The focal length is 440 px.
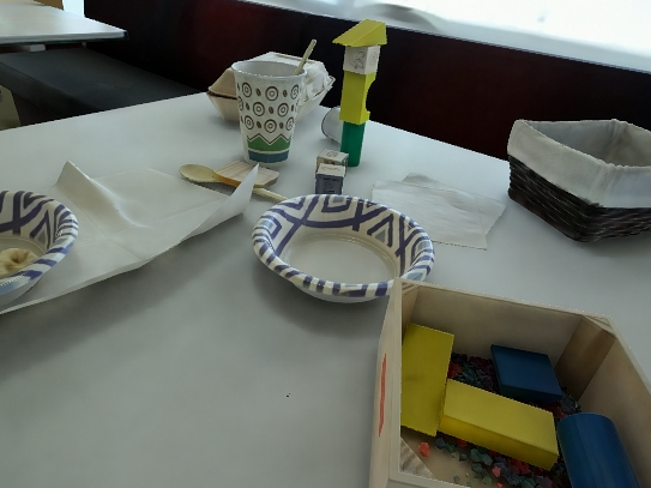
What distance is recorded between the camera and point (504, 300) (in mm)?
270

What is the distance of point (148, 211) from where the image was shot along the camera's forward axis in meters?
0.430

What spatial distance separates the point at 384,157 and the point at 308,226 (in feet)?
0.823

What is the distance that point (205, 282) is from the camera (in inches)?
13.83

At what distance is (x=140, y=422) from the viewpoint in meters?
0.245

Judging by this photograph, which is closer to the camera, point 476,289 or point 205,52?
point 476,289

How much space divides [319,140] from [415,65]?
70.7 cm

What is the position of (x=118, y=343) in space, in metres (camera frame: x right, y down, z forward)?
(-0.138, 0.066, 0.290)

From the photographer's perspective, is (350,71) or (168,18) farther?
(168,18)

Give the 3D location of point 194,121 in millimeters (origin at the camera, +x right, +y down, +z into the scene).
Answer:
(-202, -189, 669)

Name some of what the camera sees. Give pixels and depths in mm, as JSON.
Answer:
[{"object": "white paper sheet", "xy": [108, 204], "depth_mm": 417}, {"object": "dark blue block", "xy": [525, 368], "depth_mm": 274}, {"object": "patterned paper bowl", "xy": [339, 248], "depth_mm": 410}, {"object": "yellow block", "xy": [507, 420], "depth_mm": 243}, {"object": "basket", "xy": [564, 176], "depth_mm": 452}, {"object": "long blue block", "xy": [592, 445], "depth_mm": 222}]

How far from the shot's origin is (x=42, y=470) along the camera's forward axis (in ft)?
0.715

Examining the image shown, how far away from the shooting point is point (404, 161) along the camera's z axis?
0.616m

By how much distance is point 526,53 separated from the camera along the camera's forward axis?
3.485 ft

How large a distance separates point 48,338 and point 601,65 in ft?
3.823

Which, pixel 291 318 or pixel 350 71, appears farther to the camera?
pixel 350 71

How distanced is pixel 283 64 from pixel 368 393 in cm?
42.6

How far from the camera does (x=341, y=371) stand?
29.0cm
